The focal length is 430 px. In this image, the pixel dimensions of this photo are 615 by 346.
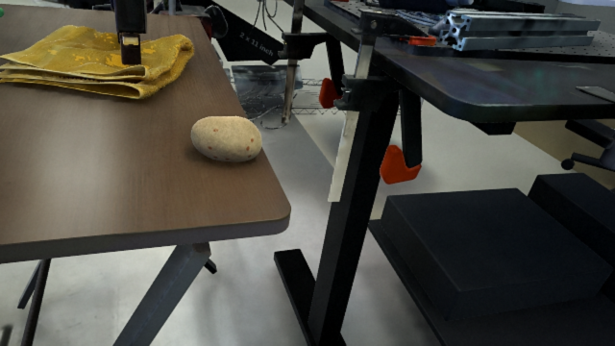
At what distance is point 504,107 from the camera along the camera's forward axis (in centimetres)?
39.3

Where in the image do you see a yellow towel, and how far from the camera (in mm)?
(79, 70), 467 mm

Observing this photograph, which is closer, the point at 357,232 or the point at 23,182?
the point at 23,182

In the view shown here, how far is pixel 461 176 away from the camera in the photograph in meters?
1.921

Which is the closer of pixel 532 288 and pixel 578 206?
pixel 532 288

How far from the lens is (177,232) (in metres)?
0.296

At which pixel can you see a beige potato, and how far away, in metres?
[228,144], 0.360 metres

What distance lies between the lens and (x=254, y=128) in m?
0.374

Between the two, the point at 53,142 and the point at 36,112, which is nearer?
the point at 53,142

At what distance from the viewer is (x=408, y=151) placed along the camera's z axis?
598mm

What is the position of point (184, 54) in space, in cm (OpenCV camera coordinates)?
(-16.4, -15.9, 57.0)

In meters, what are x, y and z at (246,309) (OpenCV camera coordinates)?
(-0.161, 0.361, 1.121)

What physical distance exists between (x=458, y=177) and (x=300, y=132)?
0.770 m

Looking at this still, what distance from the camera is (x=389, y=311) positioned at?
3.874ft

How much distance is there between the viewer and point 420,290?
1.036 meters

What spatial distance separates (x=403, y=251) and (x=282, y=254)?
337 mm

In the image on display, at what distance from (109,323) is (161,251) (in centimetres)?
27.2

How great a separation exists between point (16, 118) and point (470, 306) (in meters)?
0.914

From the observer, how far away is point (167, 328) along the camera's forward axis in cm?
104.2
